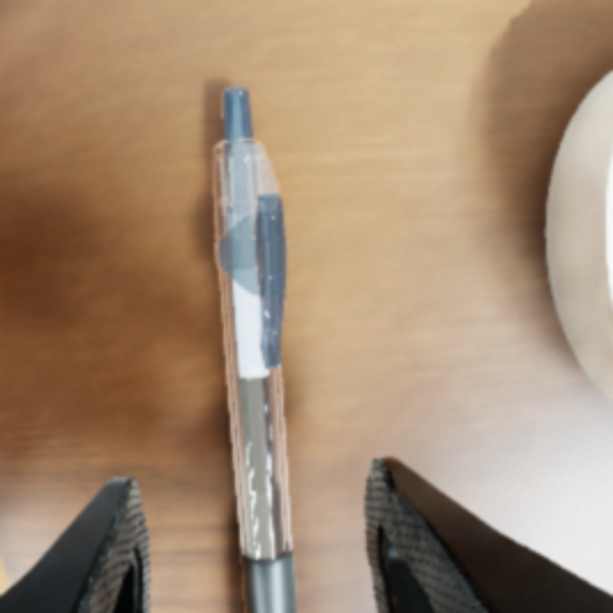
Q1. How far is the pen @ (245, 316) from me, looking through this camera? Roughly is fine.
A1. 4 in

Q2. How far is pixel (598, 321) from me, looking through this camera? Roughly is fine.
A2. 4 in

Q3. How far is pixel (102, 383) from me, looking through this camera? Roughly is fine.
A3. 5 in

Q4. How far is pixel (466, 402) from me, looking through this camera? Roughly is fine.
A4. 5 in

Q5. How far is pixel (316, 256) from me, looking through this camera? Roughly is fine.
A5. 5 in

Q6. How far is pixel (217, 17) from me, looking through this camera? Roughly is fine.
A6. 4 in

Q7. Work out how far pixel (153, 443) is from the camera's viewpoint. Roughly is fine.
A7. 5 in

